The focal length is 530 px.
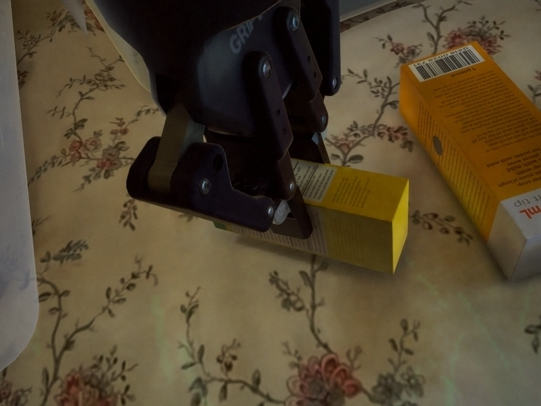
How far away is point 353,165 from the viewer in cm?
33.2

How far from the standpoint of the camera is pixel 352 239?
248mm

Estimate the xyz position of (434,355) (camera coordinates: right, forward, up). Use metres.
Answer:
(0.080, 0.257, -0.074)

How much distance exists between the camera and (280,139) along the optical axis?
0.196 m

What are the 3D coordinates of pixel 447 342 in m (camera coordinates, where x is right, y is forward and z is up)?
(0.087, 0.259, -0.068)

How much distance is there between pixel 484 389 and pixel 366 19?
0.318 meters

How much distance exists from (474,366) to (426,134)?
0.134 meters

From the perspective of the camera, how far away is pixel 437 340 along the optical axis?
0.851 feet

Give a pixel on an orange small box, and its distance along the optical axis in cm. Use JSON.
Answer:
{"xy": [502, 185], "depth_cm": 25.5}

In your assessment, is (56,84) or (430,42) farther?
(56,84)

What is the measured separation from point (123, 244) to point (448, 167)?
19.7 cm

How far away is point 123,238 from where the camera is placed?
12.81 inches

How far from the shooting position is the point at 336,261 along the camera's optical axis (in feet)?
0.946

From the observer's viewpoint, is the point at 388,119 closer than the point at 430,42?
Yes

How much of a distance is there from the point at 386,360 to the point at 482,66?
177mm

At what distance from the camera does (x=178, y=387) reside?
266mm

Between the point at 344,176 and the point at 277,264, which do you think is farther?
the point at 277,264

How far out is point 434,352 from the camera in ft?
0.845
